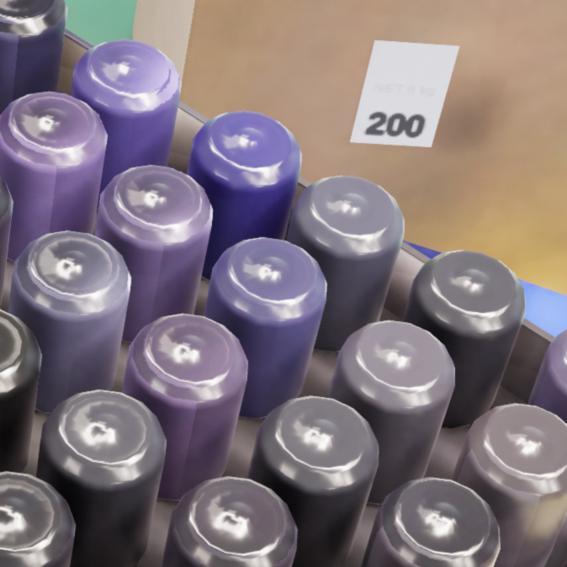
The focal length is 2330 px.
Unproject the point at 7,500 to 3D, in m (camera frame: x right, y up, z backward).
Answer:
(-0.124, -0.097, -1.045)

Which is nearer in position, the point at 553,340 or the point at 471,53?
the point at 553,340

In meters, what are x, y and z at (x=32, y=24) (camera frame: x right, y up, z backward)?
(-0.137, 0.142, -1.273)

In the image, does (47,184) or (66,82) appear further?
(66,82)

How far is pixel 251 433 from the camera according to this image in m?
1.21

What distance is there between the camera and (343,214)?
120.6 centimetres

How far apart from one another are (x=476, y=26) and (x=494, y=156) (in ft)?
0.53

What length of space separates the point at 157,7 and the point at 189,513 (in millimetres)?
1280

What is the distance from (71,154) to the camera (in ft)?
3.97

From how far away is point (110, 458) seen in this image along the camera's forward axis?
1075 mm

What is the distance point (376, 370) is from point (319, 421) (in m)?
0.05

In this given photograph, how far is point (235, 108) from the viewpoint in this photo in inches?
81.75

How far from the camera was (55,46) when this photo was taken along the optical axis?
4.236 feet

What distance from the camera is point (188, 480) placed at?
1157 mm

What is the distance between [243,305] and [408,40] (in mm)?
911

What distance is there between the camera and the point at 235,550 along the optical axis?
41.35 inches

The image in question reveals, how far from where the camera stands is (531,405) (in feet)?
3.92

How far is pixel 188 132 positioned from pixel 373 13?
0.72 metres

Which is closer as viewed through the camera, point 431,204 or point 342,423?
point 342,423

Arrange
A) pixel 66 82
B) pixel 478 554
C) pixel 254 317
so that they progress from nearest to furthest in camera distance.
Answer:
pixel 478 554, pixel 254 317, pixel 66 82

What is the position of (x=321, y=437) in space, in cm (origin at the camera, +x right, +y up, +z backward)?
(1.8, -7.3, -109.8)

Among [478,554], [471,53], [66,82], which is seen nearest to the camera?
[478,554]

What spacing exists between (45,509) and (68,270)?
0.15 metres
